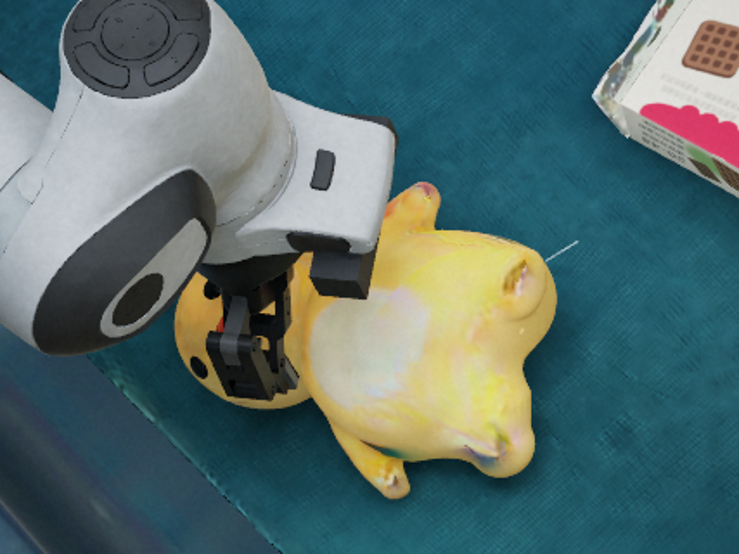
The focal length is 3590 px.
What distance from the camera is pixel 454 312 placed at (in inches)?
75.49

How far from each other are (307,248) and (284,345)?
182mm

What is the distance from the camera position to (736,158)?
1.986 m

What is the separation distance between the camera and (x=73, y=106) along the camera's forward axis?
1655mm

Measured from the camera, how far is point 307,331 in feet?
6.412

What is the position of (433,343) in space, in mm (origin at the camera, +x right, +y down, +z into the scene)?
(34, 36, 1914)

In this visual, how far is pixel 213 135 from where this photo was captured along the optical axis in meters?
1.682

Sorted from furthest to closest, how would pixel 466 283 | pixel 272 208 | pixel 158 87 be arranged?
pixel 466 283 → pixel 272 208 → pixel 158 87

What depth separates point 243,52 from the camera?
1685mm

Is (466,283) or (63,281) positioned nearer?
(63,281)

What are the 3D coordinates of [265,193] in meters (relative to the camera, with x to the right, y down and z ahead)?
(-0.051, -0.041, 1.753)

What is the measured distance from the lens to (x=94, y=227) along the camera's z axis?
1661 millimetres

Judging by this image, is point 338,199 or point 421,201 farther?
point 421,201

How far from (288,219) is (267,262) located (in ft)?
0.205

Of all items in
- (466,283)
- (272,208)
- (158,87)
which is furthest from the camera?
(466,283)

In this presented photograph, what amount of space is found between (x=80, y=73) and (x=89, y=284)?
0.098 meters

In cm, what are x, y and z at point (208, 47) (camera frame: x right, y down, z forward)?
(-7.4, -10.6, 165.4)

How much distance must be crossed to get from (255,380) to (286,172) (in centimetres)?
14.9

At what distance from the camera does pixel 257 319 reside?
6.204 feet

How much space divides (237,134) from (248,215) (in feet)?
0.235

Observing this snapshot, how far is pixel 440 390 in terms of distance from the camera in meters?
1.922

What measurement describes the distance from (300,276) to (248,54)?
29.4cm

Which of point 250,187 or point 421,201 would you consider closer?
point 250,187
